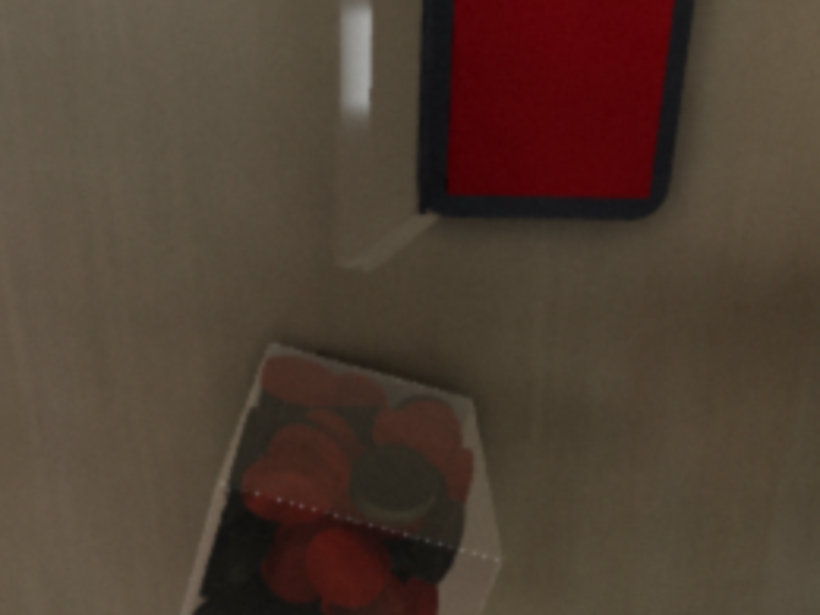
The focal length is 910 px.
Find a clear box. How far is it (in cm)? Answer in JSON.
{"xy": [304, 562], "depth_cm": 24.0}
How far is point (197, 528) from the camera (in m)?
0.36
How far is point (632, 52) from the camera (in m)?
0.28
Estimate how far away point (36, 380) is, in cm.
33.3
